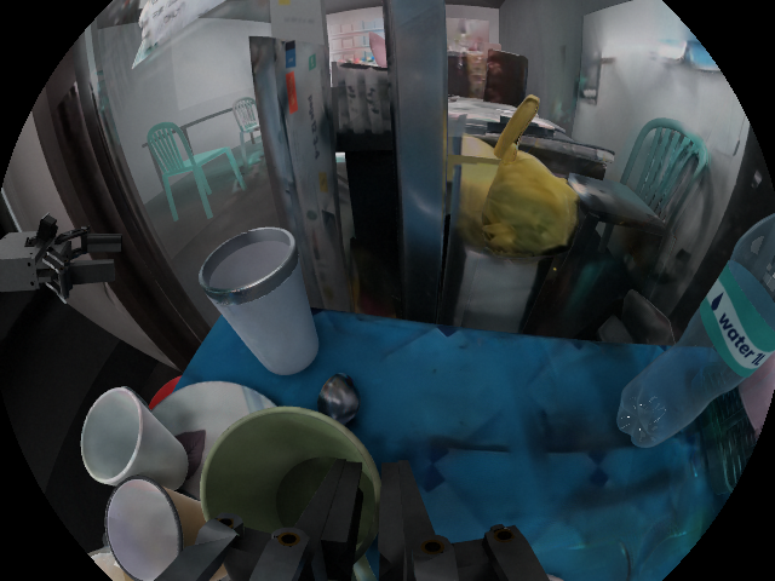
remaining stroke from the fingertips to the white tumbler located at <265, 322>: 8.9 cm
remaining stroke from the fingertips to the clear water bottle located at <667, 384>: 2.3 cm
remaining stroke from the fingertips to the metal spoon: 14.1 cm
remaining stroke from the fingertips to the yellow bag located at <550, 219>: 17.7 cm
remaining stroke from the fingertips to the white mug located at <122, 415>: 5.3 cm
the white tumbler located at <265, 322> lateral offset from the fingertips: left by 9.0 cm
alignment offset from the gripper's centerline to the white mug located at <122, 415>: left by 24.3 cm, down by 2.3 cm
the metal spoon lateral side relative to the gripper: left
